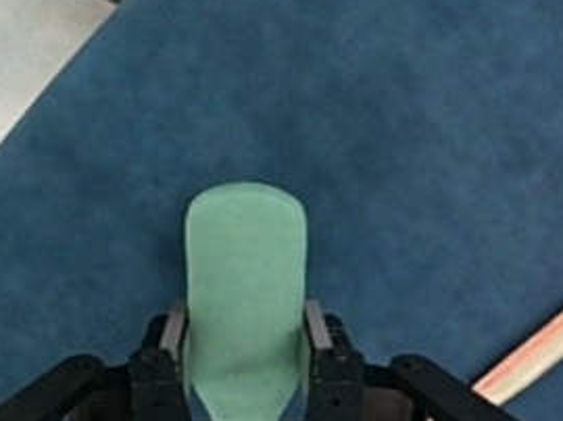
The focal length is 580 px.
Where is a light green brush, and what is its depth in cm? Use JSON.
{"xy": [253, 307], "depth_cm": 17.1}
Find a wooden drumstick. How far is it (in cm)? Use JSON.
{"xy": [505, 376], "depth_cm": 20.8}
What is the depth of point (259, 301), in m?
0.17
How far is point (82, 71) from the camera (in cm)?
20.6
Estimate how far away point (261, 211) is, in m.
0.17
